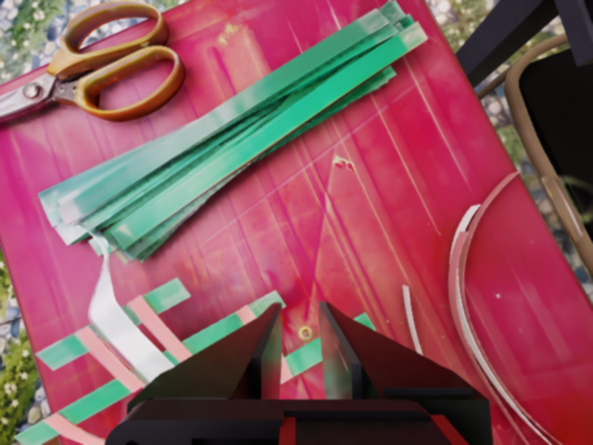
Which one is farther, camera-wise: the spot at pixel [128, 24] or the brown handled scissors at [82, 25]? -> the spot at pixel [128, 24]
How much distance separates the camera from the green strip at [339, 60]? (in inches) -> 7 inches
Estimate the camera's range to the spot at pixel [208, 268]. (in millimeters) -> 180 millimeters
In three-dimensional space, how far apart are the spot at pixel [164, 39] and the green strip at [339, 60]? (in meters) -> 0.16 meters
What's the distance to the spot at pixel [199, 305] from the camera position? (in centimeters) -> 18 centimeters
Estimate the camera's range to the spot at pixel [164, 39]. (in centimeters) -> 19 centimeters
